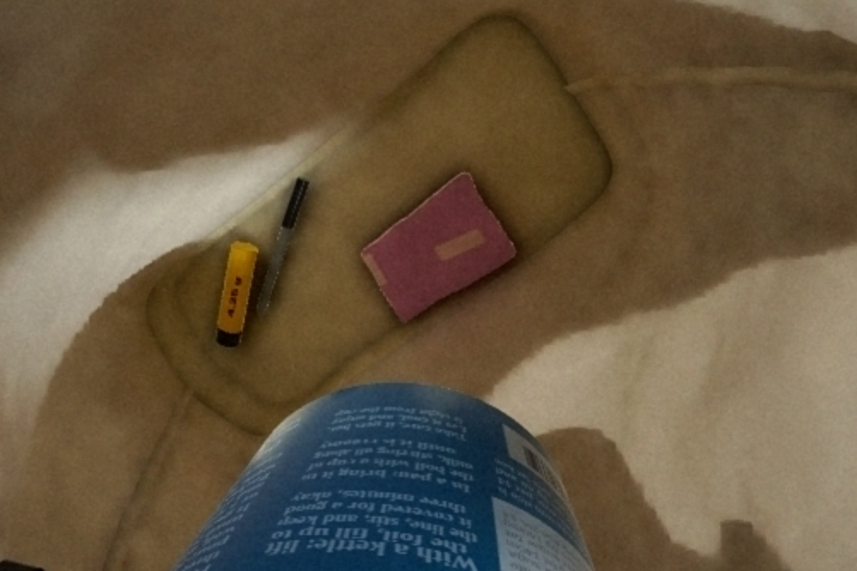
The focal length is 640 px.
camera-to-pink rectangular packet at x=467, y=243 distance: 372 mm
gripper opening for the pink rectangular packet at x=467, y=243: 53 mm
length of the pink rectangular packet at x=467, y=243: 77 mm
